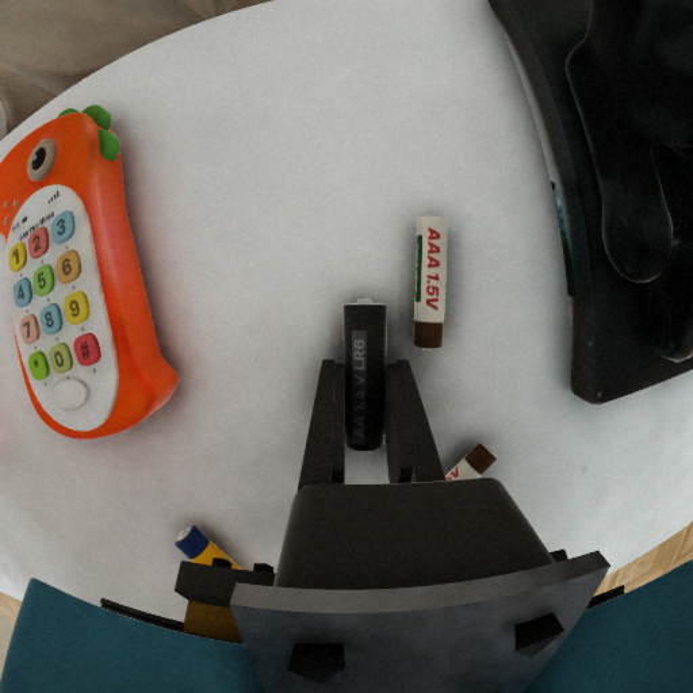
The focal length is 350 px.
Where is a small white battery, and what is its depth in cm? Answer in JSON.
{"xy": [432, 336], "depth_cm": 11.1}
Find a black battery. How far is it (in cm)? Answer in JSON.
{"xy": [359, 371], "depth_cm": 10.9}
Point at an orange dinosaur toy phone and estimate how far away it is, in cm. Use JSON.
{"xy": [95, 322], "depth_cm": 9.5}
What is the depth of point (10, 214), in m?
0.088
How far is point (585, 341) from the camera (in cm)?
11.0
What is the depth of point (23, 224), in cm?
8.8
